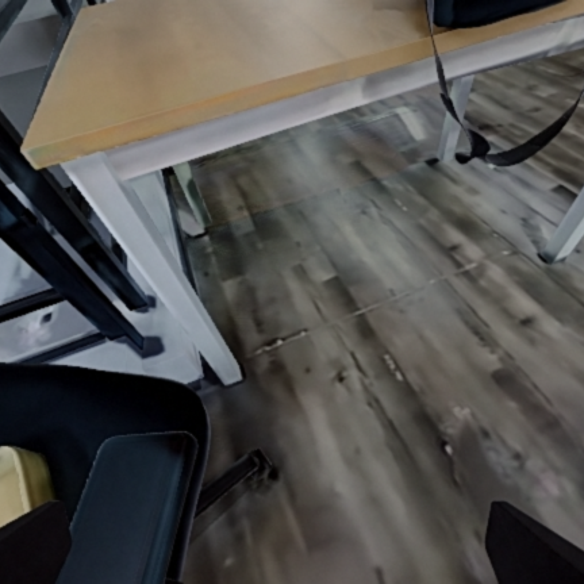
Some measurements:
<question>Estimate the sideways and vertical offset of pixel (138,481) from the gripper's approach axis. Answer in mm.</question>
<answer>left by 112mm and down by 124mm</answer>
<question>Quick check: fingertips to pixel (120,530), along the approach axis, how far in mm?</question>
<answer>119mm</answer>
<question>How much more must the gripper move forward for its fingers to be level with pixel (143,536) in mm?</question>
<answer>116mm</answer>
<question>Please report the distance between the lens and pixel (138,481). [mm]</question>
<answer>246mm</answer>
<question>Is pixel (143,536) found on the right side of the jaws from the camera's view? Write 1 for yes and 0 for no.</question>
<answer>0</answer>
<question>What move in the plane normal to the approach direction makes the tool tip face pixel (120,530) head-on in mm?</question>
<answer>left by 117mm and down by 145mm</answer>
